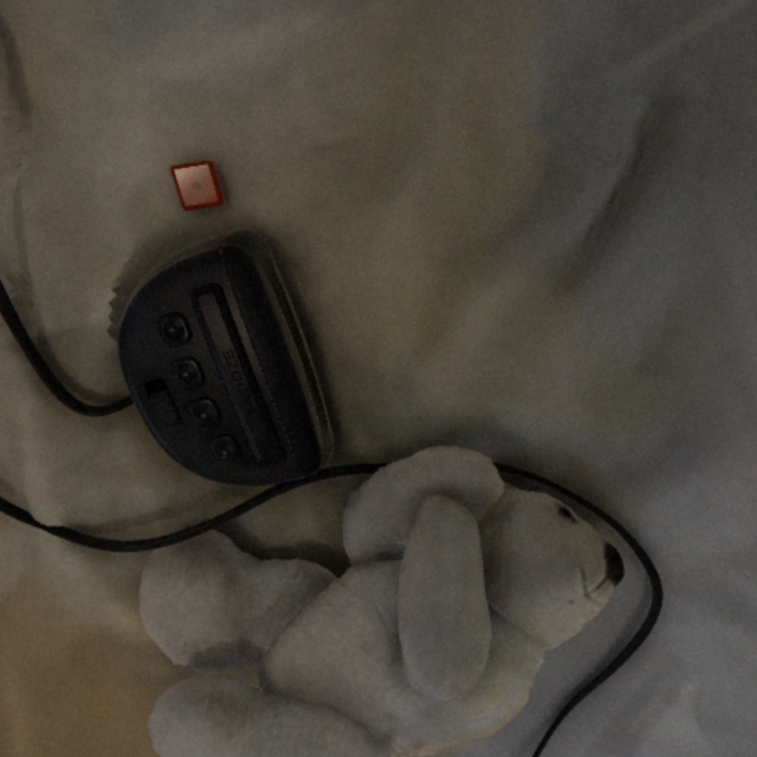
How far should the jaws open to grab the black electronic gadget at (160, 347)?
Answer:
6.7 cm
Q: distance between the black electronic gadget at (160, 347) and the white plush bear at (357, 653)?
Answer:
13.3 cm
